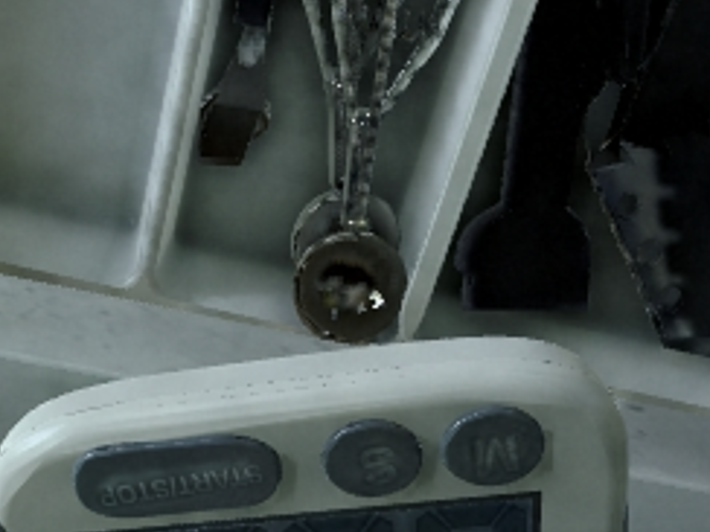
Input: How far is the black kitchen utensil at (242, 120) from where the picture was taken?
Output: It's 33.9 cm away.
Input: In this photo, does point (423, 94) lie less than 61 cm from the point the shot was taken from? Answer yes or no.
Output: yes
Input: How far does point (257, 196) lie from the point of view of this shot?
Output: About 35.9 cm.
